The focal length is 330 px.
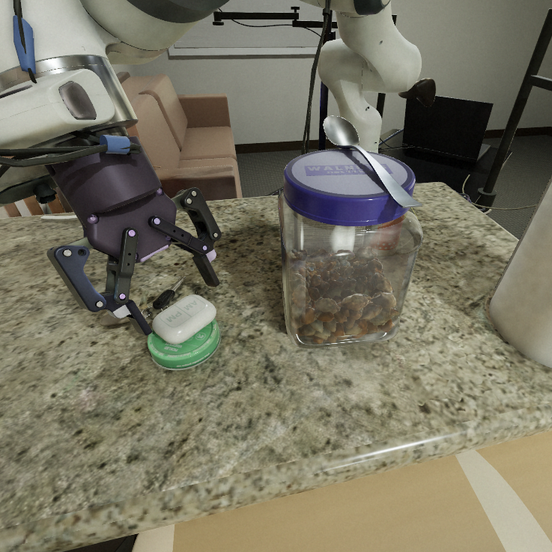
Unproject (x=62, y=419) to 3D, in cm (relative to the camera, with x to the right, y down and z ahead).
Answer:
(-18.3, 12.5, 31.1)

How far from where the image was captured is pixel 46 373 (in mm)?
351

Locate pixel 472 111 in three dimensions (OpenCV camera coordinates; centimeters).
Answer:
(76.7, -64.1, 122.2)

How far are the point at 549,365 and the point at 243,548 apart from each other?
33.7cm

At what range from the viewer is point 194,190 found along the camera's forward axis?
0.346m

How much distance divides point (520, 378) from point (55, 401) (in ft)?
1.442

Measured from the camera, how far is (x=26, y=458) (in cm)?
28.7

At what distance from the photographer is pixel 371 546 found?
0.286 meters

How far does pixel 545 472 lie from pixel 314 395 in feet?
0.832

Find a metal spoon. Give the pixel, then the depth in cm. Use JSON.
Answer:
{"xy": [344, 130], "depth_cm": 34.3}

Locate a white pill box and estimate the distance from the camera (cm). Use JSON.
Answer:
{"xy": [197, 309], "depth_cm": 35.3}

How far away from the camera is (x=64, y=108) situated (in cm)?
21.5

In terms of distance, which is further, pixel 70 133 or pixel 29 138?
pixel 70 133

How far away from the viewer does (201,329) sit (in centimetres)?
36.2

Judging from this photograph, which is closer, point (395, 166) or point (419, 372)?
point (395, 166)

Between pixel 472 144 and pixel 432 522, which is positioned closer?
pixel 432 522

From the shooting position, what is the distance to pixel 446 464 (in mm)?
330

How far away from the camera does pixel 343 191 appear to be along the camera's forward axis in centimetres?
25.2

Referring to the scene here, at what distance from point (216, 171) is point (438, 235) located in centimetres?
116.7
